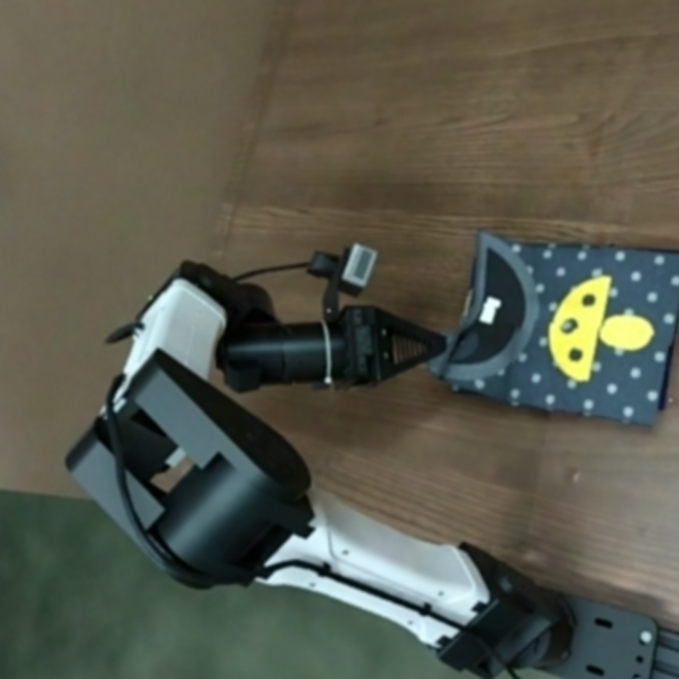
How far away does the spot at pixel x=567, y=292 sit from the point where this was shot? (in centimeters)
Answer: 80.6 cm.
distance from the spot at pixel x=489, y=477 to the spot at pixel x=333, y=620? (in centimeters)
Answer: 102.0 cm.
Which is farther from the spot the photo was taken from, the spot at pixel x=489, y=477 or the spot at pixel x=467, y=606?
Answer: The spot at pixel x=489, y=477.
